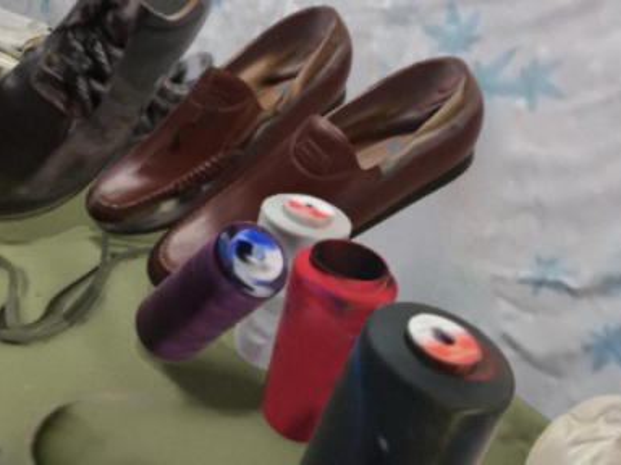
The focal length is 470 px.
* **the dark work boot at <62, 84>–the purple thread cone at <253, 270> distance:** 0.23 m
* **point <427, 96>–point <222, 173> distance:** 0.19 m
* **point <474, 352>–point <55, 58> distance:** 0.33 m
